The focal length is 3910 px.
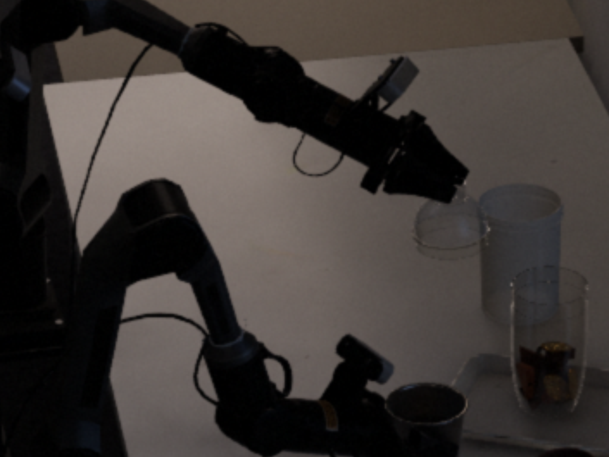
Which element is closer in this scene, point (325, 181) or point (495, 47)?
point (325, 181)

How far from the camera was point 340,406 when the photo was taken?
13.379 feet

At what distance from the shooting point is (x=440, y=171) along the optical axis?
4.34m

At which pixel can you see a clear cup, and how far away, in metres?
(551, 309), 4.277 metres

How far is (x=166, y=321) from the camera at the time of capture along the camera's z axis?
4588mm

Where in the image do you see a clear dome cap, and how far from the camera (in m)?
[456, 225], 4.301 m

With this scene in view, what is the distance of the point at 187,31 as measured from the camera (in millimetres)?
4336

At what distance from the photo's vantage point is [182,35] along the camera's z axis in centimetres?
433.1

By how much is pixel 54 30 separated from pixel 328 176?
0.66 meters

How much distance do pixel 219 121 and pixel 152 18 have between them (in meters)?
0.73

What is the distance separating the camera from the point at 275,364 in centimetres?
449.0

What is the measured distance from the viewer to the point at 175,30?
4.33 m

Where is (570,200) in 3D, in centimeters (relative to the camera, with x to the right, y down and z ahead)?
(32.8, -3.4, 483.4)

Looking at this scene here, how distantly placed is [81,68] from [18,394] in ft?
2.78

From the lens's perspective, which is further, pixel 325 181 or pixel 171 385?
pixel 325 181

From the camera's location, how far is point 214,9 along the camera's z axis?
537.3 cm

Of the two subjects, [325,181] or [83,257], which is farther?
[325,181]

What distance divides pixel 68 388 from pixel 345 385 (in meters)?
0.31

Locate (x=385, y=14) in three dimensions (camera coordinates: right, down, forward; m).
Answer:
(0.111, -0.292, 5.343)
